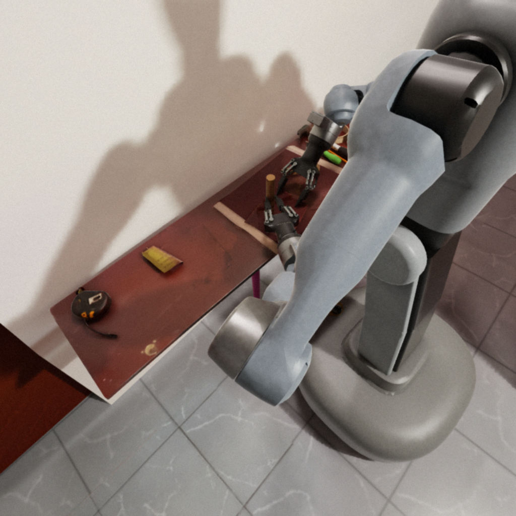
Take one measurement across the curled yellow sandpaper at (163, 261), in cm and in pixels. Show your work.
Physical size ≈ 10.0 cm
Endpoints: (146, 250), (176, 269)
Apparent size = √((176 - 146)² + (269 - 250)²) = 36 px
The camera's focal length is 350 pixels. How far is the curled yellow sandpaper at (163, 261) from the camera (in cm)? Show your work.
Depth = focal length · physical size / apparent size = 350 · 10.0 / 36 = 97.2 cm
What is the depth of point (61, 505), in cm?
119.0
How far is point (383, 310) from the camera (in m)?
0.885
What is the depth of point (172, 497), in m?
1.195
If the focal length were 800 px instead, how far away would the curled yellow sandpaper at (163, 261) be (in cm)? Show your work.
Depth = focal length · physical size / apparent size = 800 · 10.0 / 36 = 222.2 cm
